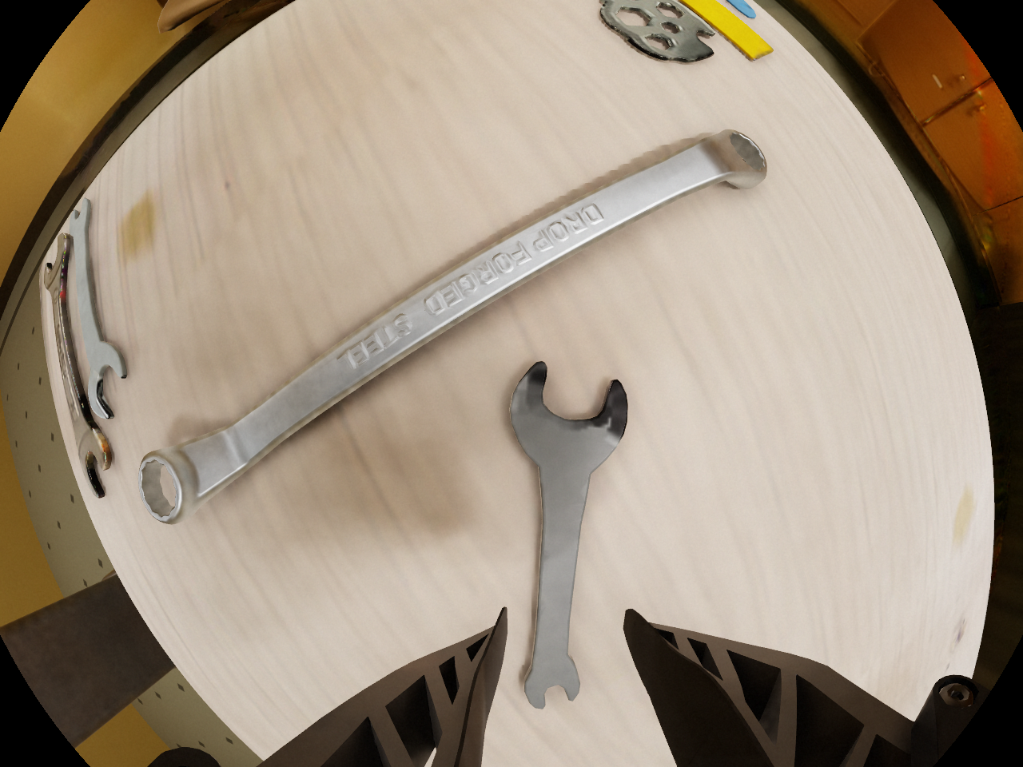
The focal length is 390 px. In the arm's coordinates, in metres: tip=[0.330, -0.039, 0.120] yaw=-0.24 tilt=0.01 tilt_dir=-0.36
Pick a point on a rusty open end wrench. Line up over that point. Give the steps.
Rusty open end wrench: at (84, 430)
Where the gripper would land: (552, 563)
Error right in the image ≈ -0.206 m
Error up in the image ≈ 0.029 m
Image right, in the arm's axes = (cos(yaw), sin(yaw)) = (cos(-0.24), sin(-0.24)) = (0.971, -0.238)
Image up, in the arm's axes = (-sin(yaw), cos(yaw)) = (0.238, 0.971)
Move = error right · image right + error up · image up = -0.206 · (0.971, -0.238) + 0.029 · (0.238, 0.971) = (-0.193, 0.077) m
Goal = tip + move = (0.330, -0.039) + (-0.193, 0.077) = (0.137, 0.038) m
Distance to move = √((-0.193)² + 0.077²) = 0.208 m
Lined up already (within 0.02 m)? 0.208 ≥ 0.02, so no
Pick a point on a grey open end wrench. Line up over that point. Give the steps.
Grey open end wrench: at (560, 478)
Where the gripper would land: (552, 563)
Error right in the image ≈ 0.002 m
Error up in the image ≈ 0.026 m
Image right, in the arm's axes = (cos(yaw), sin(yaw)) = (cos(-0.24), sin(-0.24)) = (0.971, -0.238)
Image up, in the arm's axes = (-sin(yaw), cos(yaw)) = (0.238, 0.971)
Move = error right · image right + error up · image up = 0.002 · (0.971, -0.238) + 0.026 · (0.238, 0.971) = (0.008, 0.025) m
Goal = tip + move = (0.330, -0.039) + (0.008, 0.025) = (0.338, -0.014) m
Distance to move = √(0.008² + 0.025²) = 0.026 m
Lined up already (within 0.02 m)? 0.026 ≥ 0.02, so no
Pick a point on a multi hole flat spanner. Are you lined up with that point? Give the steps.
Multi hole flat spanner: at (677, 44)
Where the gripper would land: (552, 563)
Error right in the image ≈ 0.056 m
Error up in the image ≈ 0.191 m
Image right, in the arm's axes = (cos(yaw), sin(yaw)) = (cos(-0.24), sin(-0.24)) = (0.971, -0.238)
Image up, in the arm's axes = (-sin(yaw), cos(yaw)) = (0.238, 0.971)
Move = error right · image right + error up · image up = 0.056 · (0.971, -0.238) + 0.191 · (0.238, 0.971) = (0.100, 0.172) m
Goal = tip + move = (0.330, -0.039) + (0.100, 0.172) = (0.430, 0.133) m
Distance to move = √(0.100² + 0.172²) = 0.199 m
Lined up (within 0.02 m)? 0.199 ≥ 0.02, so no
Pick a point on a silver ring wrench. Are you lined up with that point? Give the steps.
Silver ring wrench: at (435, 308)
Where the gripper would land: (552, 563)
Error right in the image ≈ -0.031 m
Error up in the image ≈ 0.070 m
Image right, in the arm's axes = (cos(yaw), sin(yaw)) = (cos(-0.24), sin(-0.24)) = (0.971, -0.238)
Image up, in the arm's axes = (-sin(yaw), cos(yaw)) = (0.238, 0.971)
Move = error right · image right + error up · image up = -0.031 · (0.971, -0.238) + 0.070 · (0.238, 0.971) = (-0.013, 0.075) m
Goal = tip + move = (0.330, -0.039) + (-0.013, 0.075) = (0.317, 0.036) m
Distance to move = √((-0.013)² + 0.075²) = 0.076 m
Lined up (within 0.02 m)? 0.076 ≥ 0.02, so no
